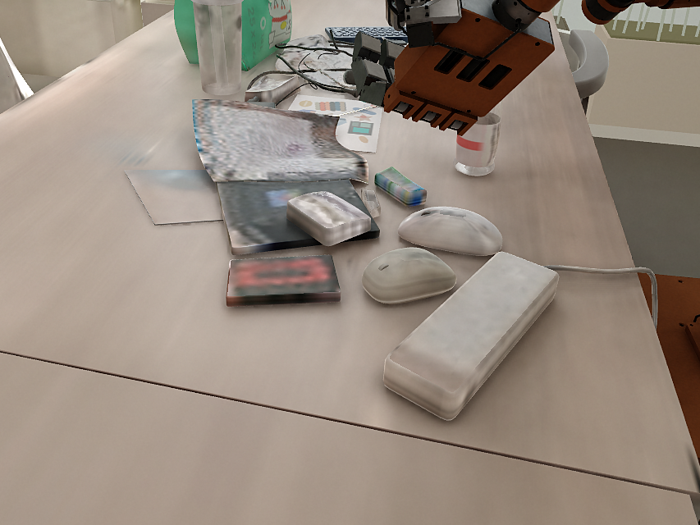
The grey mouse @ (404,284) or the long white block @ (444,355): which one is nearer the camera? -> the long white block
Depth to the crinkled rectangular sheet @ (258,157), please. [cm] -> ~104.9 centimeters
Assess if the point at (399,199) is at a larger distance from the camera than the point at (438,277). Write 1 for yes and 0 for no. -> 1
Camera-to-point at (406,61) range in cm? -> ~75.1 centimeters
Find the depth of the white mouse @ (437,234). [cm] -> ~88.1 centimeters
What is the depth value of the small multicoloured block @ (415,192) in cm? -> ~97.7 centimeters
